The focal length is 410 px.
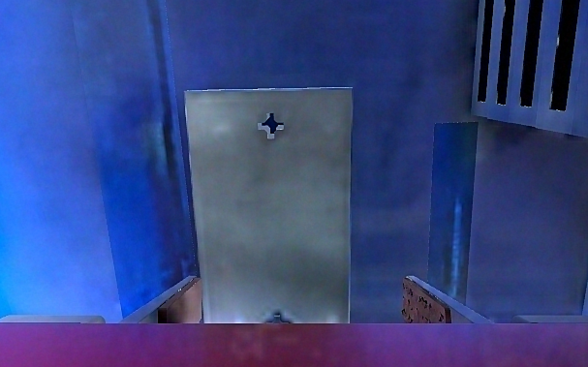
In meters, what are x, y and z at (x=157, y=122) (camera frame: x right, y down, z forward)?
(-0.095, -0.042, 0.281)

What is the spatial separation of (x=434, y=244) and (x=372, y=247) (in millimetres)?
46

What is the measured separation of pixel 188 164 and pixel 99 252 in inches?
3.89

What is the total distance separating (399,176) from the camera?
0.945ft

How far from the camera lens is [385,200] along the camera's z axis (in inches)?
11.51

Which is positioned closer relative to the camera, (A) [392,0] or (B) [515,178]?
(A) [392,0]

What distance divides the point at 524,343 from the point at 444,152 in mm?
223

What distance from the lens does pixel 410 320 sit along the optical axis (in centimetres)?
18.0

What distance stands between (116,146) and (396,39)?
20.5 centimetres

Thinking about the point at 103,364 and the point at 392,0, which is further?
the point at 392,0

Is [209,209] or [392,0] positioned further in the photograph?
[392,0]

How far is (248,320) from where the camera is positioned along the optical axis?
25.3cm

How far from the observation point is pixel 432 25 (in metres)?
0.26

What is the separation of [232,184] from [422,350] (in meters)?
0.17

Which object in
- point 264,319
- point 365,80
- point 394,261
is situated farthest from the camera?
point 394,261

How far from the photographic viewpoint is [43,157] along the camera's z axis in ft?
0.95

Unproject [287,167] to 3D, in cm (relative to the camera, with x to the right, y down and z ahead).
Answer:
(-0.4, -0.9, 22.9)

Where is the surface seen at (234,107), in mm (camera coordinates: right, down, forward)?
(-32, -41, 222)

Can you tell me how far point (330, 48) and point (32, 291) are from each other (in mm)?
289

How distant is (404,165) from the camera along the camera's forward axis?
0.938ft

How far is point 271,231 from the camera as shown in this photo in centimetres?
23.9

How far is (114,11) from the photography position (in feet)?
0.87

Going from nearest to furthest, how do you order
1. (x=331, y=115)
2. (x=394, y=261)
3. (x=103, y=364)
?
(x=103, y=364) < (x=331, y=115) < (x=394, y=261)
